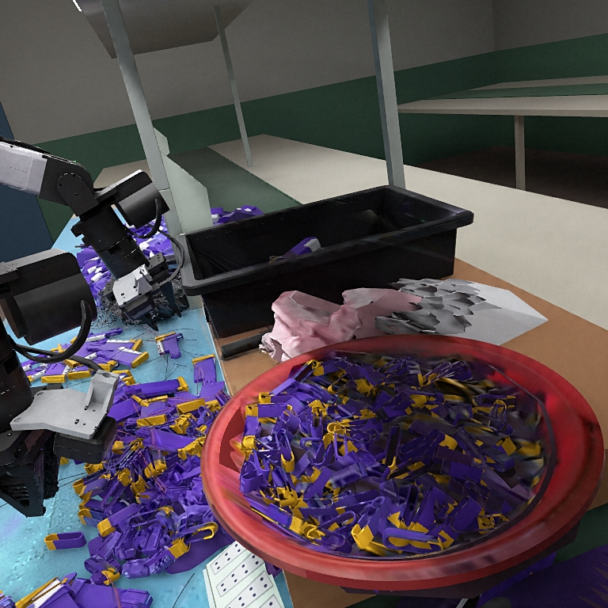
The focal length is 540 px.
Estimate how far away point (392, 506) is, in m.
0.39
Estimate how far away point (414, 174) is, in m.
1.84
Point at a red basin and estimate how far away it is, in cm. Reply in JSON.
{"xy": [585, 462], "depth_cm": 37.4}
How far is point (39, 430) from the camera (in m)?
0.47
